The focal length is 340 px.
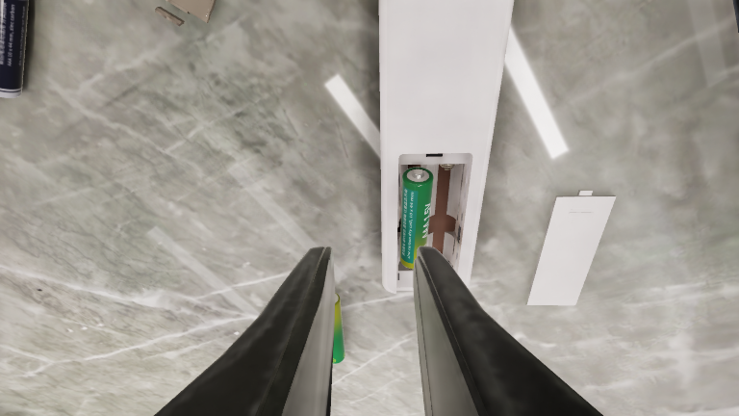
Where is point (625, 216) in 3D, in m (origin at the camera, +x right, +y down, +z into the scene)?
(0.108, 0.003, 0.144)

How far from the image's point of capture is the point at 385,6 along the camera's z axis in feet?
0.291

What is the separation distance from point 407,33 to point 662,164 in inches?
4.52

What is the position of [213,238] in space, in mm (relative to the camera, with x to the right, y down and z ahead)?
(-72, 14, 156)

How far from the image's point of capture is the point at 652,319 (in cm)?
17.3

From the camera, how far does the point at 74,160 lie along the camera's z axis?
13.9cm

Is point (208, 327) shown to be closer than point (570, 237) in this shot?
No

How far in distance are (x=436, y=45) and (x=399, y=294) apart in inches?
4.57

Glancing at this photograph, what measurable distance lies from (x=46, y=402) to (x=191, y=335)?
0.135 metres

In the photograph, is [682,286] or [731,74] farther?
[682,286]

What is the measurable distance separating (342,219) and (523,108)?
0.083m

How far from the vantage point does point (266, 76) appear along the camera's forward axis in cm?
12.0

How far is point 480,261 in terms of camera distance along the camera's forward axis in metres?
0.158

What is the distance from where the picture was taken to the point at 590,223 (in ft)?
0.471

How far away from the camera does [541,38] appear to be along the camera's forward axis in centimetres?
11.2

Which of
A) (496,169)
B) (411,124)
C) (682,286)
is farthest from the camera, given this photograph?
(682,286)

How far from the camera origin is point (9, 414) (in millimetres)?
236
